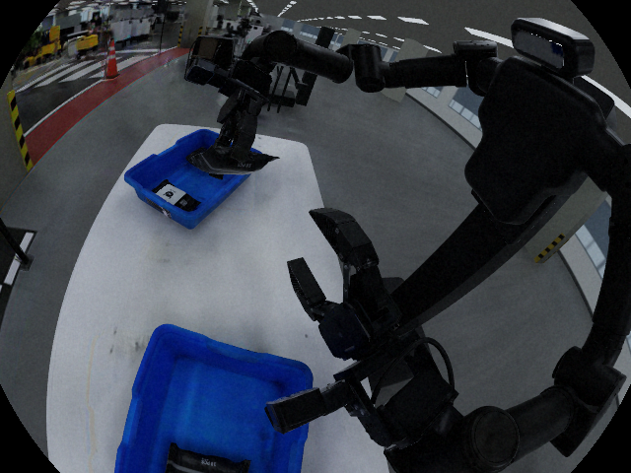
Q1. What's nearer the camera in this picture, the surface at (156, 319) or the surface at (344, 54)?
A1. Measured from the camera, the closer of the surface at (156, 319) and the surface at (344, 54) is the surface at (156, 319).

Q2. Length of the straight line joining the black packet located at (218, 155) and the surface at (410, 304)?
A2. Taking depth into account, the black packet located at (218, 155) and the surface at (410, 304) are 0.779 metres apart.

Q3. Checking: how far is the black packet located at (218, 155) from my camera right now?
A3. Looking through the camera, the black packet located at (218, 155) is about 0.320 metres away.

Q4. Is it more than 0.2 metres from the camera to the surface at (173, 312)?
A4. Yes.

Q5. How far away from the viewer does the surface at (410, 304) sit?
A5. The depth of the surface at (410, 304) is 0.802 metres.

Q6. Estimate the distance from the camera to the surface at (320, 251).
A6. Measured from the camera, the surface at (320, 251) is 0.575 metres away.

